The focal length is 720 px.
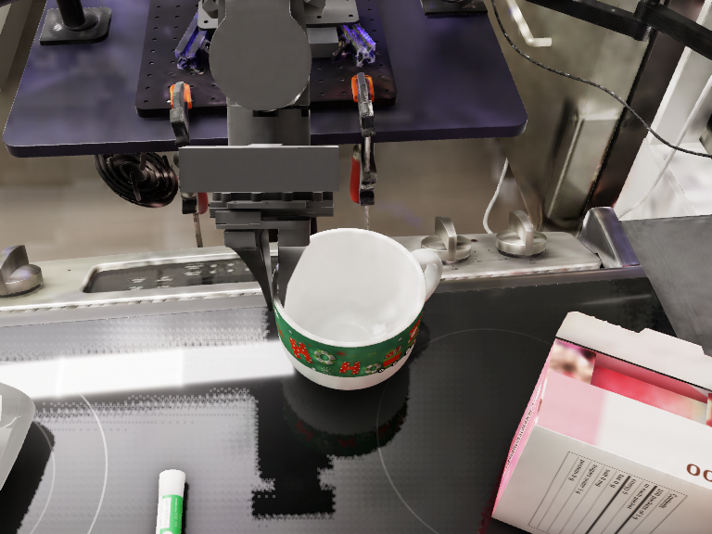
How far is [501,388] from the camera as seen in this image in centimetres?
61.1

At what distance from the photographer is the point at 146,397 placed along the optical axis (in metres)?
0.596

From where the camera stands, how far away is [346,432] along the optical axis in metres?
0.581

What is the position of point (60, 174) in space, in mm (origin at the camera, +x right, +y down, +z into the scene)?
(-865, -270, 2109)

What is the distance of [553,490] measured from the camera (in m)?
0.472

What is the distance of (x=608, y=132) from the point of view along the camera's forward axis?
5.342 ft

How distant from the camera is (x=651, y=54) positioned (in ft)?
4.855

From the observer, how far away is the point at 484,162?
2195mm

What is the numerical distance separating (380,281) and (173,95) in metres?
0.334

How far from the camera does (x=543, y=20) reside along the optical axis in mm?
1753

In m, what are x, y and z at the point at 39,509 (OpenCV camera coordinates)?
(-0.235, 0.180, 0.533)

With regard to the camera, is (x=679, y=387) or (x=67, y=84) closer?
(x=679, y=387)

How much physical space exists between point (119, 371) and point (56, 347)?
64 mm

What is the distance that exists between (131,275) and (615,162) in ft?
4.318

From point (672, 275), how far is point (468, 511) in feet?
1.083

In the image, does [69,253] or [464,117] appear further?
[69,253]
